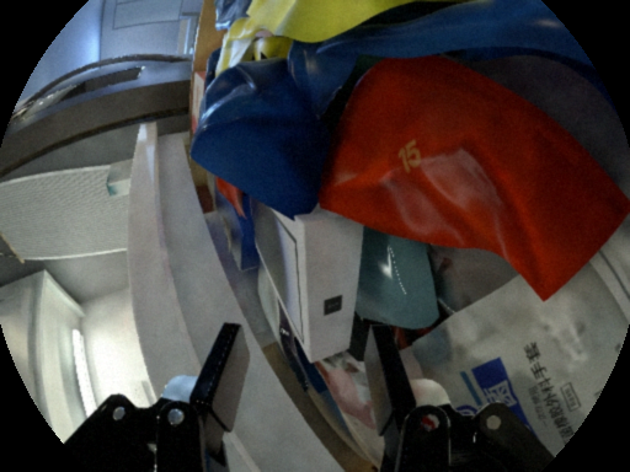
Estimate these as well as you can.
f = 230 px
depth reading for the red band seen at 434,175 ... 0.054 m
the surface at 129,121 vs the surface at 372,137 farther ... the surface at 129,121
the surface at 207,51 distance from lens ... 0.285 m
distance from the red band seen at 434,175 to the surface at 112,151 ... 0.618 m
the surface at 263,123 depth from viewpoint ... 0.068 m
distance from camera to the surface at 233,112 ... 0.066 m
